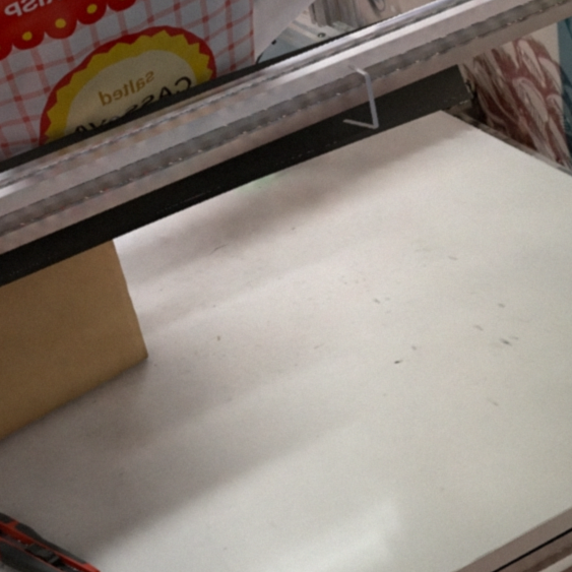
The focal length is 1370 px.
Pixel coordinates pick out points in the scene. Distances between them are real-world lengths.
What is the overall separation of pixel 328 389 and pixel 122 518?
223 millimetres

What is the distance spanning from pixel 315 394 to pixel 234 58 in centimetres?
49.9

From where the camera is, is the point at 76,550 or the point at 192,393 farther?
the point at 192,393

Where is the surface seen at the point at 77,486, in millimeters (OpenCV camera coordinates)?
(-180, 173, 1177)

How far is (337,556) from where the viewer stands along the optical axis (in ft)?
3.407

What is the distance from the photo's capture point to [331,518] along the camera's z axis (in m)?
1.076

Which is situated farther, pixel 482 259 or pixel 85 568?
pixel 482 259

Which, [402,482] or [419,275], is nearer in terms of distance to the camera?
[402,482]

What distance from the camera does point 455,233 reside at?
55.76 inches

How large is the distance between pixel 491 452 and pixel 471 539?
0.103m

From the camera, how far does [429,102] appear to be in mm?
820

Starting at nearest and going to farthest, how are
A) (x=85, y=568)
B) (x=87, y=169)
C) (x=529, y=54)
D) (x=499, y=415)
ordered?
(x=87, y=169)
(x=85, y=568)
(x=499, y=415)
(x=529, y=54)

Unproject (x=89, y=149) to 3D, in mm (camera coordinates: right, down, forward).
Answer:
(-105, -73, 737)

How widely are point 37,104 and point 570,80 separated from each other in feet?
3.064

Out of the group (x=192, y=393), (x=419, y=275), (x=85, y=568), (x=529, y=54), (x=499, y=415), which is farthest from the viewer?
(x=529, y=54)

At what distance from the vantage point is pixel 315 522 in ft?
3.531

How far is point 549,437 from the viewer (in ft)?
3.637

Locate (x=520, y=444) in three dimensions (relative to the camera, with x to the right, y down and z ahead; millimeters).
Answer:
(191, 129, 1108)

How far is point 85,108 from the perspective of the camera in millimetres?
734

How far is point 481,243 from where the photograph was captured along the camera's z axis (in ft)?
4.557

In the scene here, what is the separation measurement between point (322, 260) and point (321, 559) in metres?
0.450

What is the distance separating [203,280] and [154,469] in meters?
0.308

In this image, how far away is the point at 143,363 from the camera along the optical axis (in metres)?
1.323
